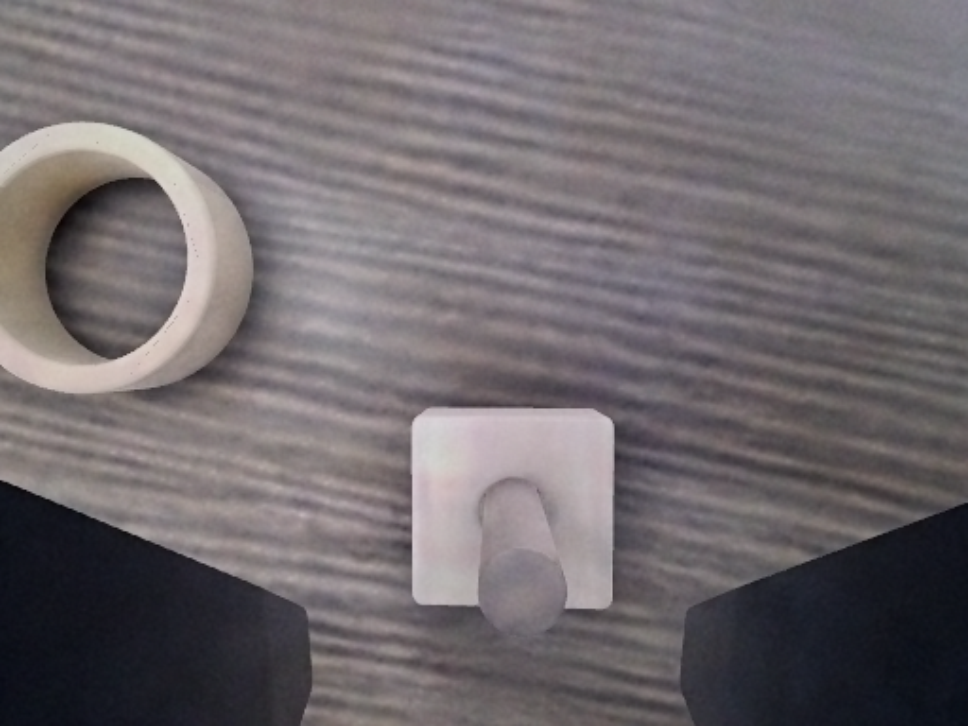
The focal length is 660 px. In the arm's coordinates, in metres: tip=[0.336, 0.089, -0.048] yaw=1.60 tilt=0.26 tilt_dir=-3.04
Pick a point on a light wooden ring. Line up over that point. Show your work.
Light wooden ring: at (27, 329)
Going straight down, the gripper lands at: (496, 600)
Error right in the image ≈ -0.074 m
Error up in the image ≈ 0.040 m
Image right, in the arm's axes = (cos(yaw), sin(yaw)) = (cos(1.60), sin(1.60)) = (-0.029, 1.000)
Image up, in the arm's axes = (-sin(yaw), cos(yaw)) = (-1.000, -0.029)
Move = error right × image right + error up × image up = -0.074 × (-0.029, 1.000) + 0.040 × (-1.000, -0.029) = (-0.038, -0.075) m
Target = tip + move = (0.336, 0.089) + (-0.038, -0.075) = (0.298, 0.014) m
Length of the move = √((-0.038)² + (-0.075)²) = 0.084 m
Lined up before moving (within 0.02 m)? 0.084 ≥ 0.02, so no
